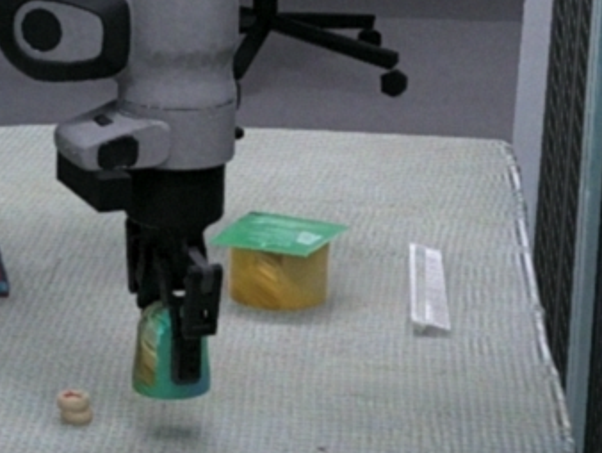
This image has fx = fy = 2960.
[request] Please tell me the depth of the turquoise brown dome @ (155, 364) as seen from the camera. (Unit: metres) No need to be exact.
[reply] 2.2m
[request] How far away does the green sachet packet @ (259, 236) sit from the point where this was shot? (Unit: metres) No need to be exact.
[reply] 2.6m
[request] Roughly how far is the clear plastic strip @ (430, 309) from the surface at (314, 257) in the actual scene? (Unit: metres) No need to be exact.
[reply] 0.1m
